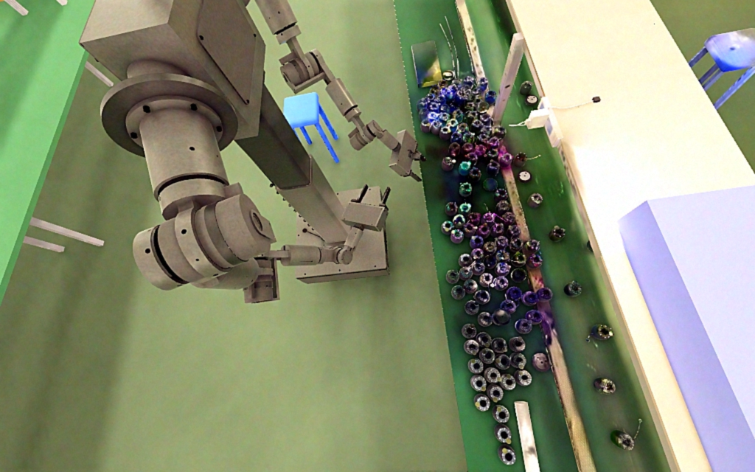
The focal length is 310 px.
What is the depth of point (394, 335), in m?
1.940
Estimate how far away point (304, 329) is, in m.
2.045
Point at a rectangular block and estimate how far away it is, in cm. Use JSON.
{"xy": [426, 57], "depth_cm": 166.2}
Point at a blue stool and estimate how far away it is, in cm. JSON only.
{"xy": [726, 47], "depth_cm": 171.2}
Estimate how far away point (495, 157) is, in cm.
137.6
